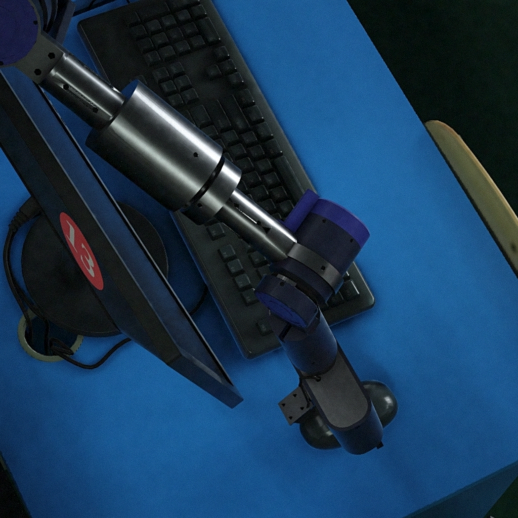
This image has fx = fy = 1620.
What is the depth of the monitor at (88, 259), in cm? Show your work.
True size ≈ 15.8 cm
Edges: (34, 304), (143, 216)
Size in pixels = √((143 − 34)² + (304 − 216)²) = 140 px
Distance from the camera = focal length × true size / size in pixels = 1620 × 15.8 / 140 = 182.8 cm
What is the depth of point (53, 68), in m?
1.33
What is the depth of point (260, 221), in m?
1.40
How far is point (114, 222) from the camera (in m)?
1.61
